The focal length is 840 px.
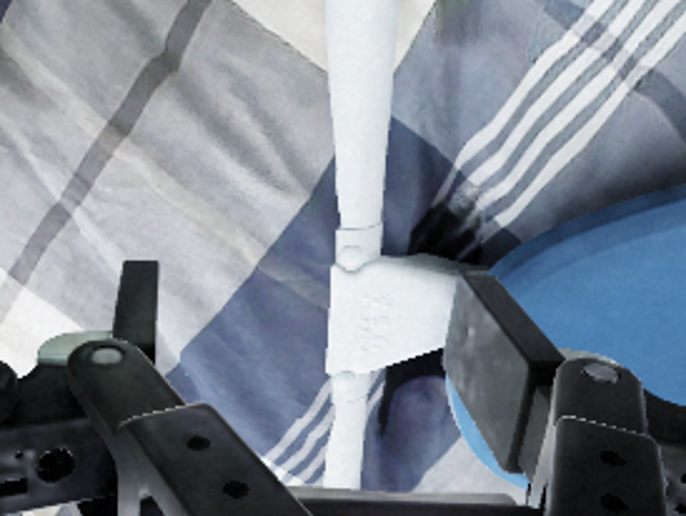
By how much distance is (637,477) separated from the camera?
102mm

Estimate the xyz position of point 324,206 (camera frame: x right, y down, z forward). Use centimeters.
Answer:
(-0.9, -2.1, 35.0)

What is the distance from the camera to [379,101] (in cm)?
33.8

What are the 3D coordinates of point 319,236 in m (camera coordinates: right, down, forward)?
(-0.011, -0.009, 0.353)

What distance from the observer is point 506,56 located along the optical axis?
14.29 inches

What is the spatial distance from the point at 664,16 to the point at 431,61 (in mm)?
88

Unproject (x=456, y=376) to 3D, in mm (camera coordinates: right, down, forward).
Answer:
(21, 23, 171)

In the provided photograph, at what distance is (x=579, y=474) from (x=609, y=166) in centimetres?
29.1

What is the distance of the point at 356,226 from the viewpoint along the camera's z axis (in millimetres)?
356

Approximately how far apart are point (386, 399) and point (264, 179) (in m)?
0.135

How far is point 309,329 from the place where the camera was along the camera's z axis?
1.205 ft

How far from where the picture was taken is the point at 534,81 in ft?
1.196

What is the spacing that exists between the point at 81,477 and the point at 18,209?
252 mm

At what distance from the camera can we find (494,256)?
0.396 m

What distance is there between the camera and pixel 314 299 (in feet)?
1.187

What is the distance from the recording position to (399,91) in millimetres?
346
